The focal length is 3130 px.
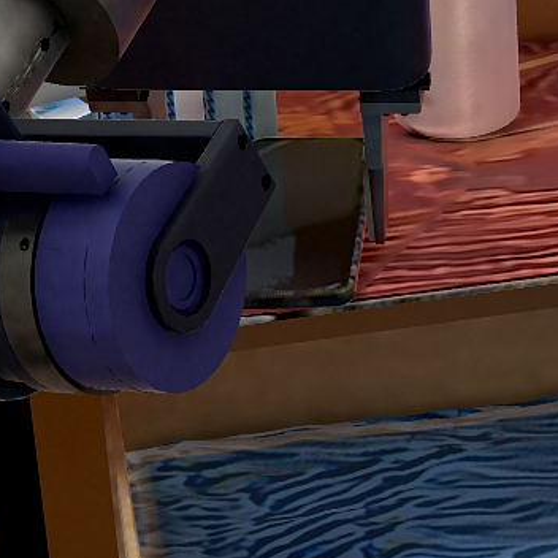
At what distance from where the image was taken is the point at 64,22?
1.120m

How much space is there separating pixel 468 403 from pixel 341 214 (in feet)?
0.735

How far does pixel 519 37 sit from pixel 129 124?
67.2 centimetres

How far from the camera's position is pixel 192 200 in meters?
0.987

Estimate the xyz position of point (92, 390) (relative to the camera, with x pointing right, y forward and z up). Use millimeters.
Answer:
(-60, 1002, -36)

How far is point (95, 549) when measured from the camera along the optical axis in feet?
7.289

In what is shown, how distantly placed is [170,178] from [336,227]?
0.502 meters

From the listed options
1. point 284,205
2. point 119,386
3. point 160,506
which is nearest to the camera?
point 119,386

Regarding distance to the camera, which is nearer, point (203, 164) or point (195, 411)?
point (203, 164)

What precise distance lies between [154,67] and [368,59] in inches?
3.78

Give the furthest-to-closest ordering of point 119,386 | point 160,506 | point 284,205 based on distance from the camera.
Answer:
point 160,506, point 284,205, point 119,386

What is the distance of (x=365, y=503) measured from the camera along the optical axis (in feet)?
5.250

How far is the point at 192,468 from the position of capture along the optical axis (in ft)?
5.388

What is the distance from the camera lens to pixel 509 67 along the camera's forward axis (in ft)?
5.164

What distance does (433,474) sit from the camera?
1.620 m

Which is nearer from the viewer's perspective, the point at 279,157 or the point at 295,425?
the point at 279,157

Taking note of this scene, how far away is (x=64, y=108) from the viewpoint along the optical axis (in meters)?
1.483

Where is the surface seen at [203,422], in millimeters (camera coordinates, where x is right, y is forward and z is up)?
(-40, 1668, -76)

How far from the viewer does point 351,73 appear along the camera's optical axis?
137.5cm

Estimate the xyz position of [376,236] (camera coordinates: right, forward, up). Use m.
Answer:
(0.045, 1.451, 0.019)

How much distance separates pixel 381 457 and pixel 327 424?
52mm

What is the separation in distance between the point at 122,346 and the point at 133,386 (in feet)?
0.069
